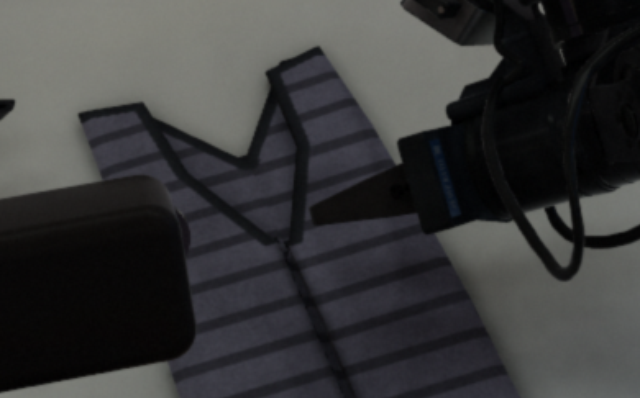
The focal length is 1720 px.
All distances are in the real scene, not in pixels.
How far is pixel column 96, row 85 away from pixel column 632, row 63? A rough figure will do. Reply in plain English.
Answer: About 44 cm, straight-line.
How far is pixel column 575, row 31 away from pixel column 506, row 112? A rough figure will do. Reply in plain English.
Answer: About 6 cm, straight-line.
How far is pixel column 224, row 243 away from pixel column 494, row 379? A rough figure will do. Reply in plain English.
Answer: About 18 cm, straight-line.
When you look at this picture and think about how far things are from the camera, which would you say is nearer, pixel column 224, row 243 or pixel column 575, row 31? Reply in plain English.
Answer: Pixel column 575, row 31, by the look of it.
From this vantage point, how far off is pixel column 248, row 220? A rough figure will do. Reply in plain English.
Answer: Looks like 99 cm.
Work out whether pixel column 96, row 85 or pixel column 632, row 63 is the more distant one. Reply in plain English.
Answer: Pixel column 96, row 85 sits farther back.
